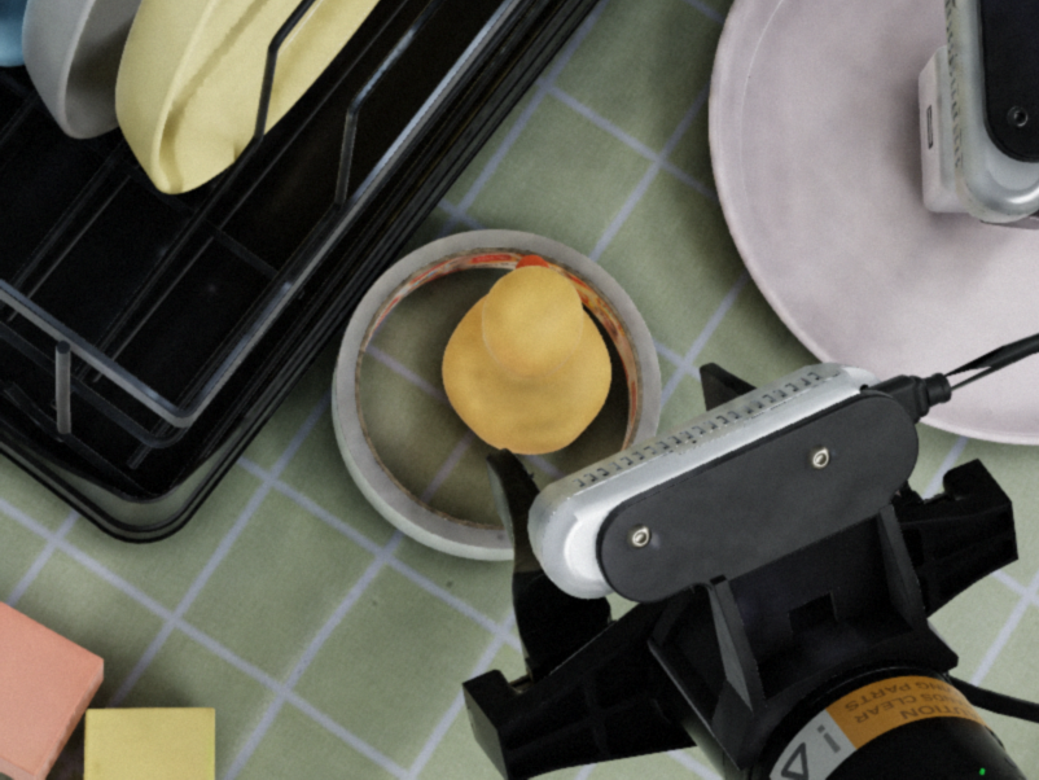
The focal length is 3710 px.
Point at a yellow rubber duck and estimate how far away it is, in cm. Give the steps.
Pixel: (527, 356)
Edge pixels: (472, 307), (589, 424)
Size in pixels = √((589 - 472)² + (424 - 307)²) = 165 px
True size ≈ 4.7 cm
Distance from the camera = focal length × true size / size in pixels = 3710 × 4.7 / 165 = 105.7 cm
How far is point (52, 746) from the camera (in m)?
0.973
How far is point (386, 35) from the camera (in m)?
1.069
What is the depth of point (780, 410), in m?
0.848
